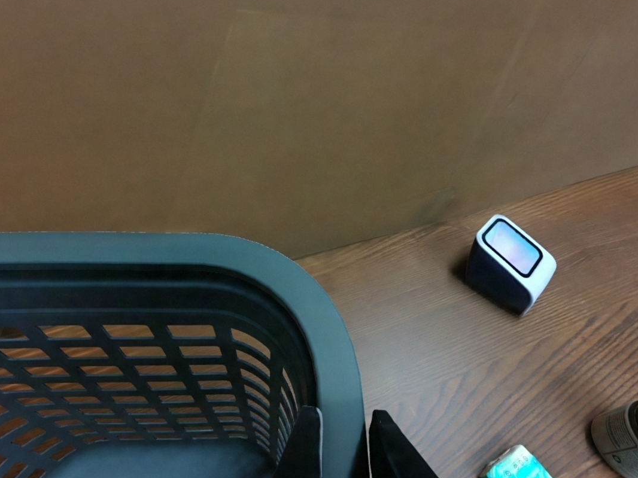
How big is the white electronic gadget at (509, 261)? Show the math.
Actual size: about 10.9 cm
Endpoints: (486, 295), (528, 235)
Apparent size = sqrt((528 - 486)^2 + (295 - 235)^2) = 73 px
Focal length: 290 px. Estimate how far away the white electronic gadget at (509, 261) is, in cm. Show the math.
Depth = focal length * actual size / apparent size = 290 * 10.9 / 73 = 43.3 cm
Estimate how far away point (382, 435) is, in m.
0.073
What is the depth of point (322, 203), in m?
0.437
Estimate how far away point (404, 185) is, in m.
0.466
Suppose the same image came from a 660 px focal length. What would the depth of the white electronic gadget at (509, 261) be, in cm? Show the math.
Depth = focal length * actual size / apparent size = 660 * 10.9 / 73 = 98.5 cm
